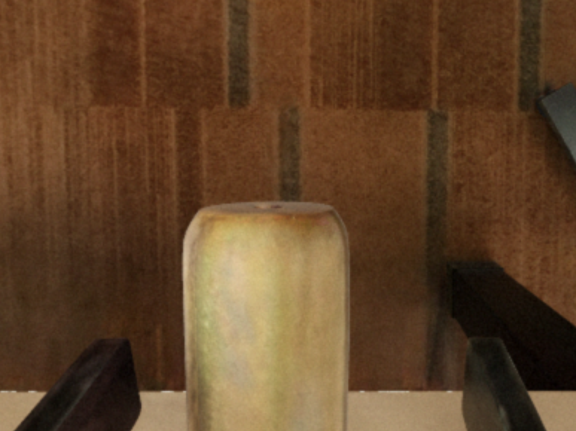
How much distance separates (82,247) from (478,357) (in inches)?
40.48

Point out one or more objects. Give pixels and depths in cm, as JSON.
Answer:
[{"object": "foosball rod", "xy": [246, 397], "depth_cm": 8.7}]

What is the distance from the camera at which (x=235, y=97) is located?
35.77 inches

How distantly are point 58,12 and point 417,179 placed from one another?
81.8cm

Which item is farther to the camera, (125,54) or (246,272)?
(125,54)

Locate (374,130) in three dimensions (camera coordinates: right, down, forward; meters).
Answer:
(0.186, -0.181, 0.876)

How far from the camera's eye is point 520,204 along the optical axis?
85.3cm

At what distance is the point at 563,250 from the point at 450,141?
0.341 meters

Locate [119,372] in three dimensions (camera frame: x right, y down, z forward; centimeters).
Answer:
(-3.4, 3.3, 10.1)

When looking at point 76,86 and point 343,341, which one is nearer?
point 343,341

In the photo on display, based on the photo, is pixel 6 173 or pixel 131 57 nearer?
pixel 131 57

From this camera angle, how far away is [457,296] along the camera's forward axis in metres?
0.816

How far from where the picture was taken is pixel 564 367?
442 mm

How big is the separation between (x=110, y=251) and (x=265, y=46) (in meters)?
0.546

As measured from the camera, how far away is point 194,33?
2.959 feet

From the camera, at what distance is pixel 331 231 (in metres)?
0.089

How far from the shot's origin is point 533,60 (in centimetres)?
80.6

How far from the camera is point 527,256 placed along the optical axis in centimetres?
86.6
